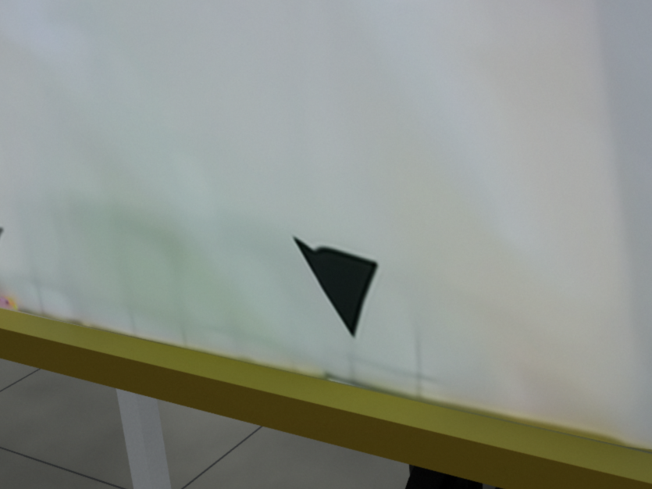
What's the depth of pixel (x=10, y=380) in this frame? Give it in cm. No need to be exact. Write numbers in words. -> two hundred thirty-six centimetres
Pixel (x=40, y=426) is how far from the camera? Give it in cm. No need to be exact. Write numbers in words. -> two hundred sixteen centimetres
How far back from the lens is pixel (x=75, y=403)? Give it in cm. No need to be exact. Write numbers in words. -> two hundred twenty-three centimetres
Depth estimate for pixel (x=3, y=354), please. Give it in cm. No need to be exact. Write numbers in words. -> seventy-eight centimetres
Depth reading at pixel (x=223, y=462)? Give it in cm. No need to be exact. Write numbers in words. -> one hundred ninety-seven centimetres
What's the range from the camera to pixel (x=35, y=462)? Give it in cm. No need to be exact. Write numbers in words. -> two hundred three centimetres
